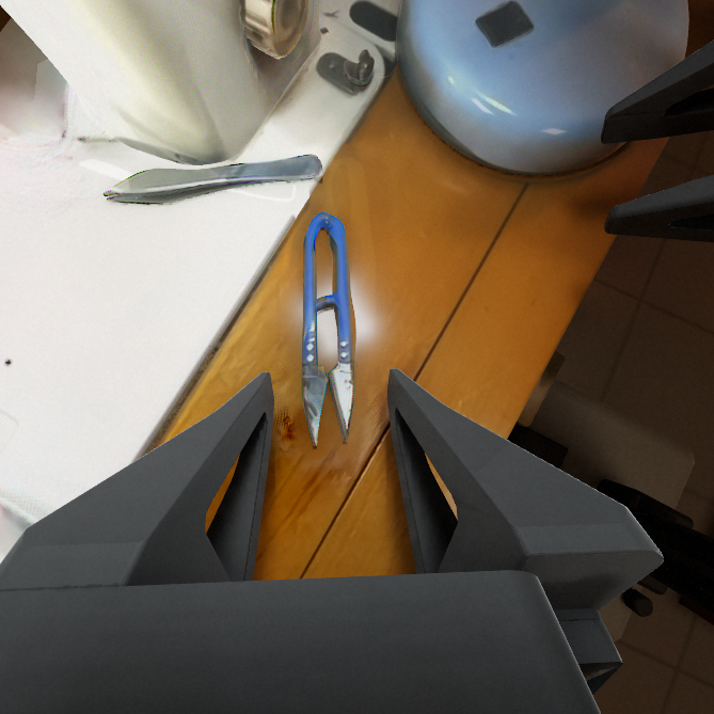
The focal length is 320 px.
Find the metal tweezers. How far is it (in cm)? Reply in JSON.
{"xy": [143, 187], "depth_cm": 15.3}
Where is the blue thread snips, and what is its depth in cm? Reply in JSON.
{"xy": [343, 306], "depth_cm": 15.4}
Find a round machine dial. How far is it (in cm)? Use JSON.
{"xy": [279, 14], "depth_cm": 12.0}
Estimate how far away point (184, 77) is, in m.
0.121
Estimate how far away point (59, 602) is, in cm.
3.8
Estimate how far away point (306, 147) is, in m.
0.163
